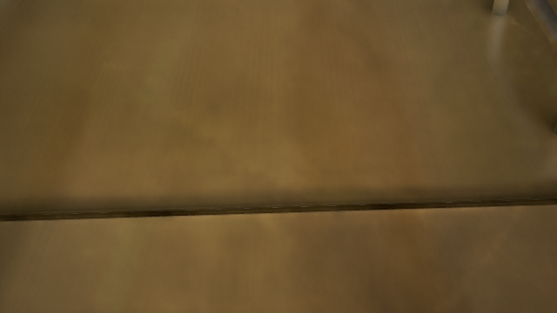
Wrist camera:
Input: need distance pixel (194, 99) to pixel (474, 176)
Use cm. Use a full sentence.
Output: A string stretched from pixel (194, 99) to pixel (474, 176) would measure 13.1 cm.
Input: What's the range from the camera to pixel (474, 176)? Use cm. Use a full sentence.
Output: Pixel (474, 176) has a depth from the camera of 22.8 cm.
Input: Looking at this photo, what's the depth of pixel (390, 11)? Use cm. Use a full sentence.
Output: Pixel (390, 11) has a depth from the camera of 32.5 cm.
